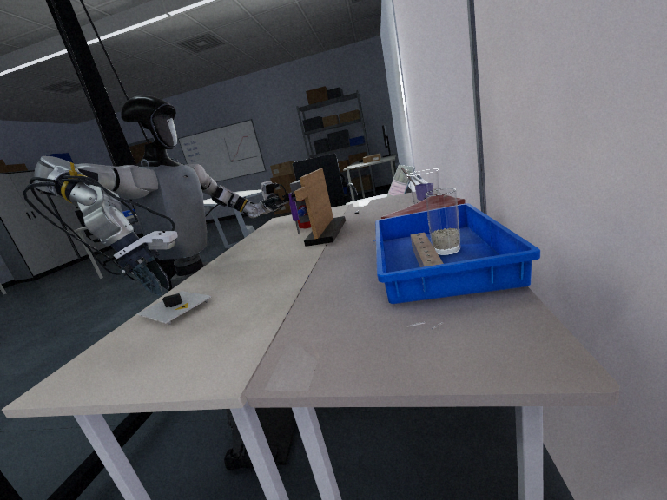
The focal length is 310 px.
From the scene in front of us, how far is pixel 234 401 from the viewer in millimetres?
380

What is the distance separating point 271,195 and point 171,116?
17.08 inches

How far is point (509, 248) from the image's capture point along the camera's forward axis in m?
0.534

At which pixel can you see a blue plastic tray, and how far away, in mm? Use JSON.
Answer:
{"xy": [470, 271], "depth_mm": 470}

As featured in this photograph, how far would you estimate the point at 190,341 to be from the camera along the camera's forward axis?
536mm

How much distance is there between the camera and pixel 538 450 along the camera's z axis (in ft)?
1.296

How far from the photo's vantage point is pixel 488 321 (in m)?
0.416

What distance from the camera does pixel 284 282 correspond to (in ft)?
2.303

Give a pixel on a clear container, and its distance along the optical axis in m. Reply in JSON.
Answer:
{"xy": [430, 178], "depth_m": 1.034}

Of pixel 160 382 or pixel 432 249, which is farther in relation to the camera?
pixel 432 249

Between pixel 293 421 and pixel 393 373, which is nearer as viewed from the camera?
pixel 393 373

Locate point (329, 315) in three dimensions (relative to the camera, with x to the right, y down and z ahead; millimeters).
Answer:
(-7, 112, 522)

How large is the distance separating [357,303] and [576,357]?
0.305 metres

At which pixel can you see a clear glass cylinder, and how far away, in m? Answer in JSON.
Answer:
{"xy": [442, 201], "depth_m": 0.606}

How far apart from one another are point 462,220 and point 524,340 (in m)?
0.464

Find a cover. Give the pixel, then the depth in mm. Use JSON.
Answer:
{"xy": [181, 302], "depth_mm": 684}

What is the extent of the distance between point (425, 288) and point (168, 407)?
397 mm

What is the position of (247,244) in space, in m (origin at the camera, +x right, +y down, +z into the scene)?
(-0.321, -0.021, 1.138)

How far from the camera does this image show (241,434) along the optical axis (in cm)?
46.8

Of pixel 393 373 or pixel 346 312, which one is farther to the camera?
pixel 346 312

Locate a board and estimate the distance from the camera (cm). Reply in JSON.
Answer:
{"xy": [313, 204], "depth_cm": 93.0}

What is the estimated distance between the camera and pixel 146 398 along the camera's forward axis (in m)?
0.415
